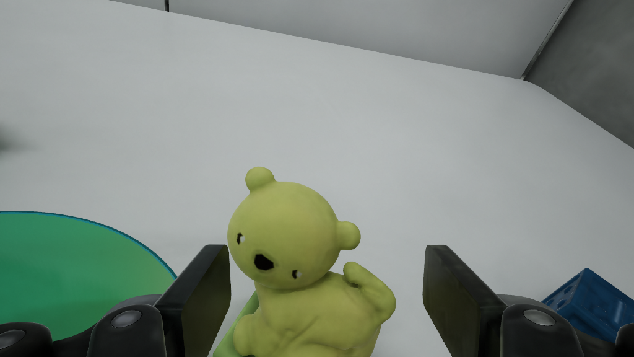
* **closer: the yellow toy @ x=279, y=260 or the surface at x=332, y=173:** the yellow toy @ x=279, y=260
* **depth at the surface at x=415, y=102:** 57 cm
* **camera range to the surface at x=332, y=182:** 34 cm
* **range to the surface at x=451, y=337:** 9 cm
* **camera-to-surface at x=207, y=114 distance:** 37 cm
